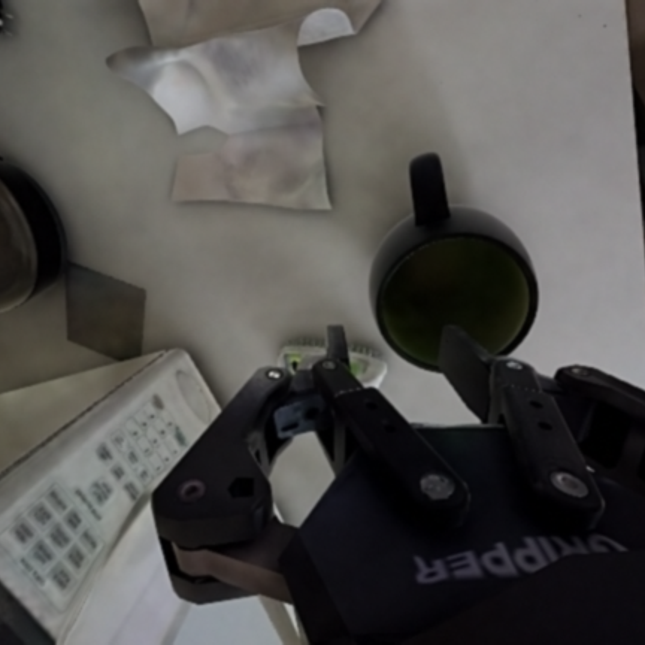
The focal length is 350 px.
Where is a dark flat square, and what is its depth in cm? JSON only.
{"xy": [97, 323], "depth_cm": 42.8}
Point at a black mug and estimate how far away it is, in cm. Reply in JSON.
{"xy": [499, 275], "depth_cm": 27.3}
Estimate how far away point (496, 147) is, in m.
0.263
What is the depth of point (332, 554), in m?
0.062
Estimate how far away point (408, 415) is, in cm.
37.0
